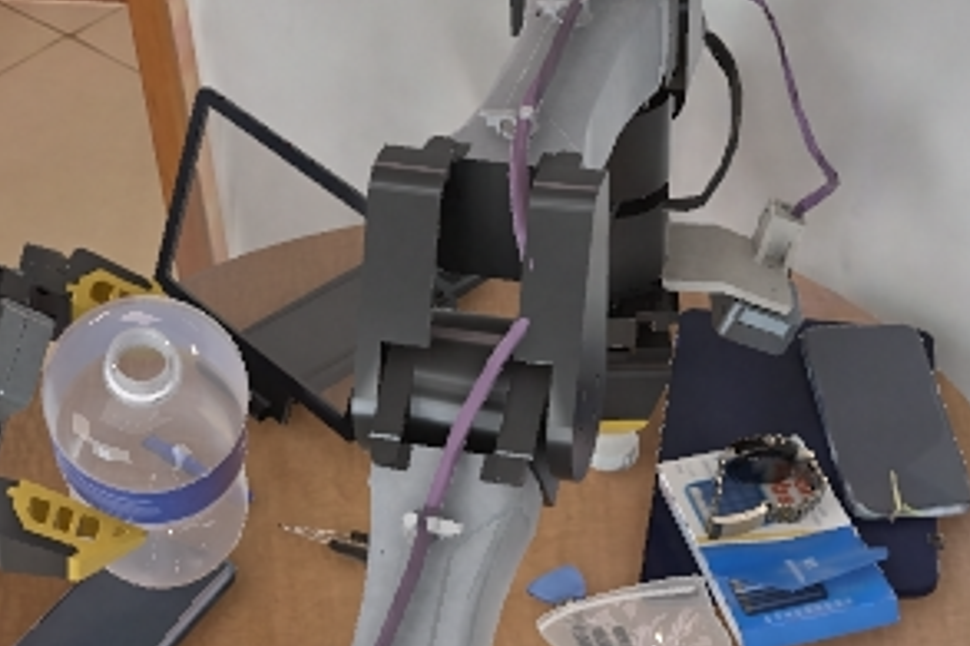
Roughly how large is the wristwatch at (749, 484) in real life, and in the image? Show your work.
Actual size ~ 6.0 cm
Endpoints: (711, 493), (820, 469)
Apparent size = sqrt((820 - 711)**2 + (493 - 469)**2) = 112 px
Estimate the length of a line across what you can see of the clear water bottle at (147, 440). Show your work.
Actual size ~ 8.3 cm
Endpoints: (50, 440), (248, 440)
Apparent size = 248 - 50 = 198 px
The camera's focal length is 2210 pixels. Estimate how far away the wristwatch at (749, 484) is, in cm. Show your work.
Distance from the camera = focal length * actual size / apparent size = 2210 * 6.0 / 112 = 118.4 cm
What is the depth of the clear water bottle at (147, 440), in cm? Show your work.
Distance from the camera = focal length * actual size / apparent size = 2210 * 8.3 / 198 = 92.6 cm
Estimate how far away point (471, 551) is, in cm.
85.4
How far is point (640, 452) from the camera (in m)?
1.241
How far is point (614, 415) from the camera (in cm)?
116.0
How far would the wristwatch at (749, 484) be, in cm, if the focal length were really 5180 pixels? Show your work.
Distance from the camera = focal length * actual size / apparent size = 5180 * 6.0 / 112 = 277.5 cm
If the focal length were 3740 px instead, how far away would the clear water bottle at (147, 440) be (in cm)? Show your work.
Distance from the camera = focal length * actual size / apparent size = 3740 * 8.3 / 198 = 156.8 cm
